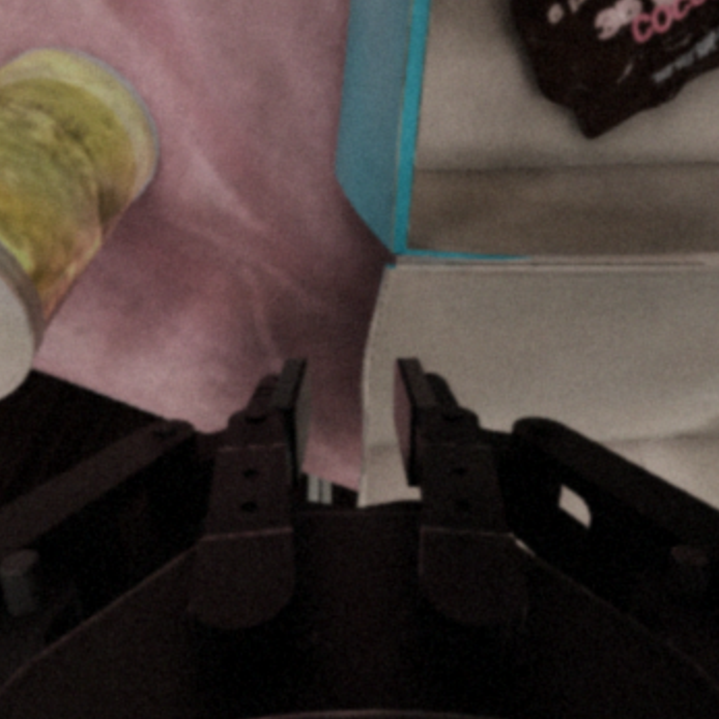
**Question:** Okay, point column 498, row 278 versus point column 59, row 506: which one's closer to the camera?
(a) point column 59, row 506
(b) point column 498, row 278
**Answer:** a

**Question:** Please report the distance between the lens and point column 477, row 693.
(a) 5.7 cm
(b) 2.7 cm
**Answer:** a

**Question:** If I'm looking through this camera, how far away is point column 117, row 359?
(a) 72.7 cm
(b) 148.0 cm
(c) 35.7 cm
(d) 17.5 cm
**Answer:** c

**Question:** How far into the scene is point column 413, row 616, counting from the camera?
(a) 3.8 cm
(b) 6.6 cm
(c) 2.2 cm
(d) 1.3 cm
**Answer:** b

